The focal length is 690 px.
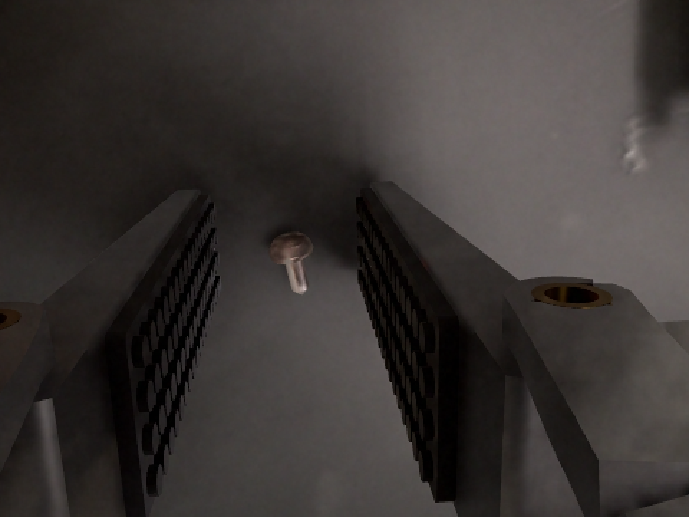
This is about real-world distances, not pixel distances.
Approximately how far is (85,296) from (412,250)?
1.58 inches

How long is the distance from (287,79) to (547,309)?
98 mm

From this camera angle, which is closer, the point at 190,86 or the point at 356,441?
the point at 190,86

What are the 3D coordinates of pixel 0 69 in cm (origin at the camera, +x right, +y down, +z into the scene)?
(-6.7, -3.7, 13.2)

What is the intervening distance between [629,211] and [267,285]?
0.256 feet

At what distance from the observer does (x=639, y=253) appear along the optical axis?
0.497 feet

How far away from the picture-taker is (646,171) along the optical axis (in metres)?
0.148

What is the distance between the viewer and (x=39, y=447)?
0.163ft

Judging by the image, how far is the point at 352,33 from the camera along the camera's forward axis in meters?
0.136

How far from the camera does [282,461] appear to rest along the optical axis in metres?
0.156

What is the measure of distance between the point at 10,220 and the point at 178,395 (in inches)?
2.97

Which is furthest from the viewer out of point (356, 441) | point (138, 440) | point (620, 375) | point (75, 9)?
point (356, 441)

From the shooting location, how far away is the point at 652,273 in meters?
0.153

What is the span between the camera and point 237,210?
0.467 ft

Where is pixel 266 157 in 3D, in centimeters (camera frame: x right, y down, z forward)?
(-1.6, -2.1, 14.0)

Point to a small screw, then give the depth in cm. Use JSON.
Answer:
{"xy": [294, 254], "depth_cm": 13.7}

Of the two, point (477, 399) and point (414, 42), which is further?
point (414, 42)

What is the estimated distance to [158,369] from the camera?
0.238ft
